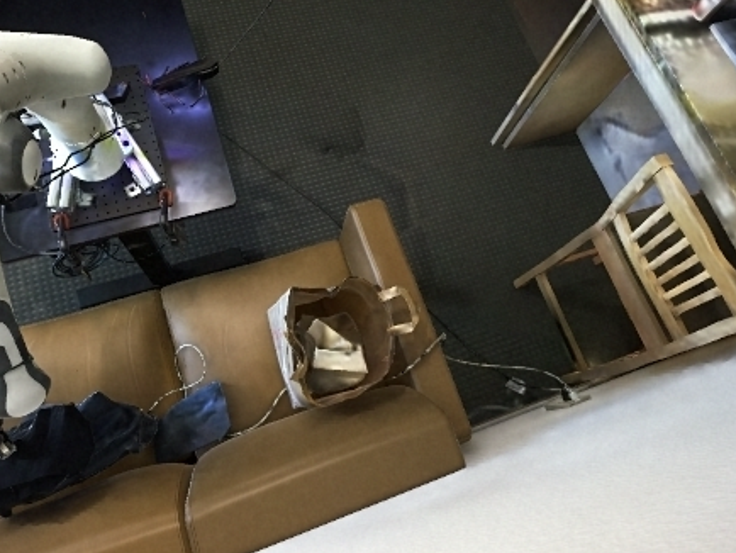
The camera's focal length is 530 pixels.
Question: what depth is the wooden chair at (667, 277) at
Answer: Roughly 1.45 m

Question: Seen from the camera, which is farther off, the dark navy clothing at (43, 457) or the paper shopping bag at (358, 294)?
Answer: The paper shopping bag

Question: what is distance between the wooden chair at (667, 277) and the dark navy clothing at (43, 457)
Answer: Roughly 1.59 m

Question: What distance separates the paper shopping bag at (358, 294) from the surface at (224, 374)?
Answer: Roughly 0.47 m

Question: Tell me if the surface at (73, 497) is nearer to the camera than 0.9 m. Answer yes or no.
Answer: No

